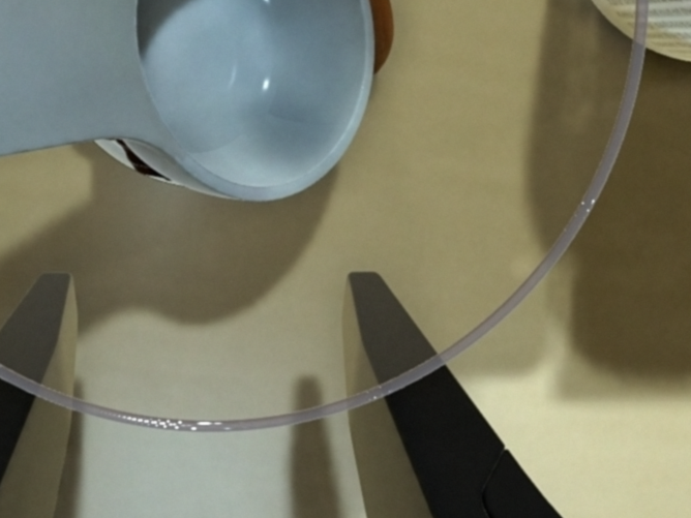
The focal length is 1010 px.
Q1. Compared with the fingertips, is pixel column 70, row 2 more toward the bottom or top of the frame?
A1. Top.

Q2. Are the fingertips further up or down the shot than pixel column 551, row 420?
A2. Up.

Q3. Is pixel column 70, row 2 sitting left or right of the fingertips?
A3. Left.

